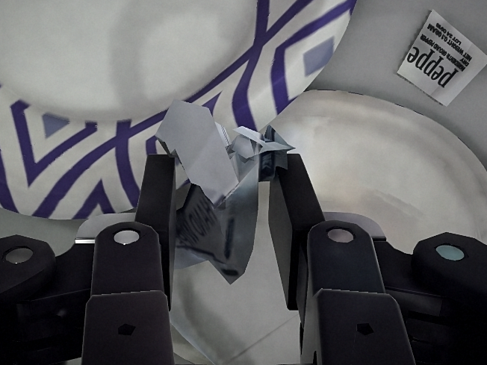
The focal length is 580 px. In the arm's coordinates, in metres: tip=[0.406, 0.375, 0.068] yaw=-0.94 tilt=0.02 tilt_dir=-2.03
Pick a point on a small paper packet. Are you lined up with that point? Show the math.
Small paper packet: pixel (458, 60)
Spot straight below the gripper: (219, 143)
Gap right in the image ≈ 0.089 m
Gap up in the image ≈ 0.015 m
Image right, in the arm's axes = (cos(yaw), sin(yaw)) = (cos(-0.94), sin(-0.94)) = (0.590, -0.808)
Image up, in the arm's axes = (-sin(yaw), cos(yaw)) = (0.808, 0.590)
Move = gap right × image right + gap up × image up = 0.089 × (0.590, -0.808) + 0.015 × (0.808, 0.590) = (0.065, -0.063) m
Goal = tip + move = (0.406, 0.375) + (0.065, -0.063) = (0.471, 0.312) m
Distance to move = √(0.065² + (-0.063)²) = 0.091 m
Lined up (within 0.02 m)? 0.091 ≥ 0.02, so no
